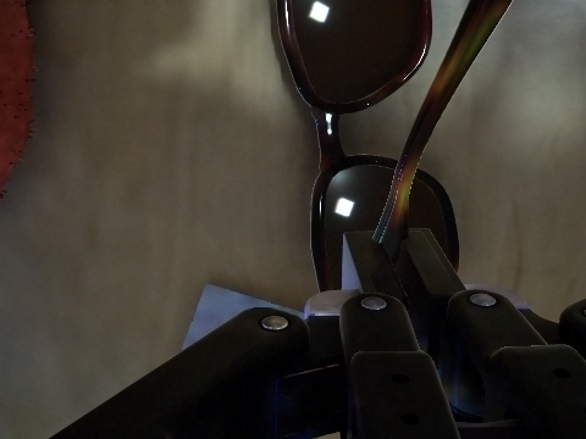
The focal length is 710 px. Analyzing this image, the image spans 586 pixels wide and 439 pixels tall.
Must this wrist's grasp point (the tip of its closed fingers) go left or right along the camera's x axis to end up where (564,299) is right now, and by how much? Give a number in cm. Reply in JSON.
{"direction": "right", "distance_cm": 7.8}

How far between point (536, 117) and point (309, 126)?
76mm

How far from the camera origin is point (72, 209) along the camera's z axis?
9.46 inches

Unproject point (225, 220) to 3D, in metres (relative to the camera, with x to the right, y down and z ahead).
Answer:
(-0.024, 0.000, 0.245)

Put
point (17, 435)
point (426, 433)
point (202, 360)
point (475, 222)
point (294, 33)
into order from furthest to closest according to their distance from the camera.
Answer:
point (17, 435)
point (475, 222)
point (294, 33)
point (202, 360)
point (426, 433)

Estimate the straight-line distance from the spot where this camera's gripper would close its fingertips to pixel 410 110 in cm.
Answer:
8.0

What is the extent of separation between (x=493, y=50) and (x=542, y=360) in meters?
0.151

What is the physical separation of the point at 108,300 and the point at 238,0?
0.115m

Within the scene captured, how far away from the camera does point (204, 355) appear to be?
0.111 meters

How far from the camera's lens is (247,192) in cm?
24.2

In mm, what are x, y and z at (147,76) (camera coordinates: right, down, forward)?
(-47, -46, 226)

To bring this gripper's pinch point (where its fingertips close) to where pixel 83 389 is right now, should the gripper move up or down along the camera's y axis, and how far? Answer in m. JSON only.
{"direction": "down", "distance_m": 0.053}

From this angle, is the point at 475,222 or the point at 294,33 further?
the point at 475,222

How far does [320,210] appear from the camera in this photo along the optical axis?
22.6 centimetres

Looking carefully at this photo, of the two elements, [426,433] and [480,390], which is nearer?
[426,433]

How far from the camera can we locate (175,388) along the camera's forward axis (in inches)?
4.04

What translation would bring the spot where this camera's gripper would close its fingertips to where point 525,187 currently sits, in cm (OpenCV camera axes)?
(5.8, -2.3, 7.4)

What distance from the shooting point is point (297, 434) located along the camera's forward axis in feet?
0.403

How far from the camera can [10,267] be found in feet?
0.809

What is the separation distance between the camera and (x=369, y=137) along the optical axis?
0.781 feet

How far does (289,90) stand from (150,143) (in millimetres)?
49

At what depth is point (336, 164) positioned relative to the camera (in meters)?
0.224

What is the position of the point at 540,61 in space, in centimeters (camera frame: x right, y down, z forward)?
(8.0, -5.1, 23.3)

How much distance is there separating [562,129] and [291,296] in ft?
0.358

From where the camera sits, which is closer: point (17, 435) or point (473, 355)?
point (473, 355)

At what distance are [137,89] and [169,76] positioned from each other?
0.037ft

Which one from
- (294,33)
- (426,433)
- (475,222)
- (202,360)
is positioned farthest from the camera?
(475,222)
